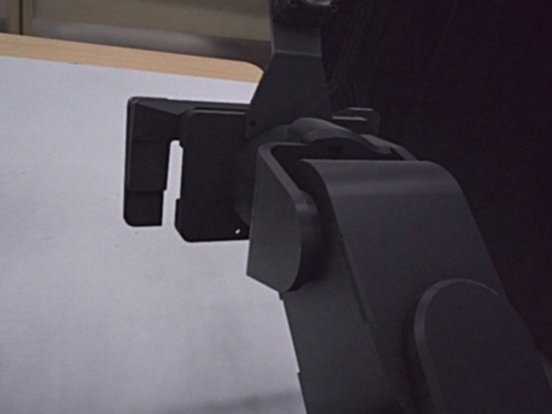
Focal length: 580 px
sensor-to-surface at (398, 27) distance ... 1.78 metres
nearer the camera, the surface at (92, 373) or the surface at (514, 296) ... The surface at (92, 373)
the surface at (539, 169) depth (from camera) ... 1.35 metres
